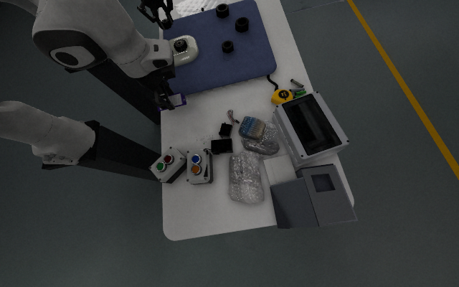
To fit around the button box seen at column 199, row 164, the fingers should spread 81 millimeters.
To fit around the clear bubble wrap seen at column 248, row 193, the fingers should spread 99 millimeters.
The longest side of the clear bubble wrap seen at column 248, row 193 is approximately 161 millimeters.
In this photo, of the grey box seen at column 318, row 205 and the clear bubble wrap seen at column 248, row 193, the one closer to the camera is the grey box.
